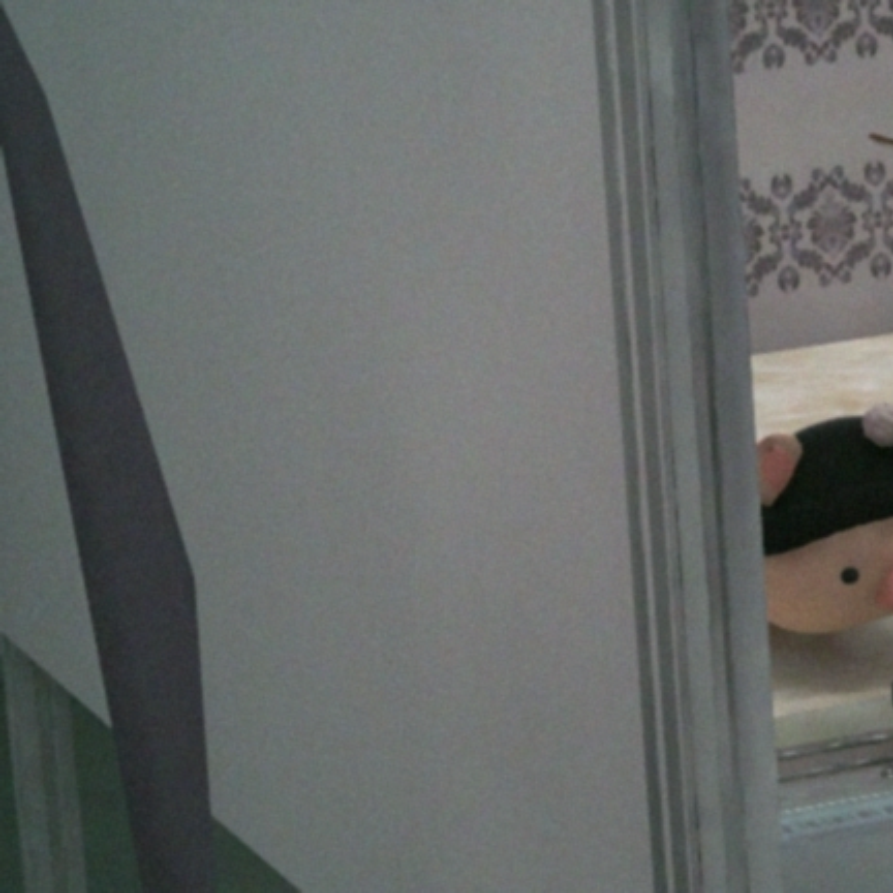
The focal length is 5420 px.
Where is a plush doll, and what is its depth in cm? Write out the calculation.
Location: (838, 513)
Opposite edges: (862, 415), (876, 619)
Span in pixels = sqrt((876 - 862)^2 + (619 - 415)^2) = 204 px
Physical span ≈ 9.5 cm
Depth = focal length * physical span / span in pixels = 5420 * 9.5 / 204 = 252.4 cm
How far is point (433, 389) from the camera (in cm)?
223.2
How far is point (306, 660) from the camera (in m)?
2.456
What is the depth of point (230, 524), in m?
2.539
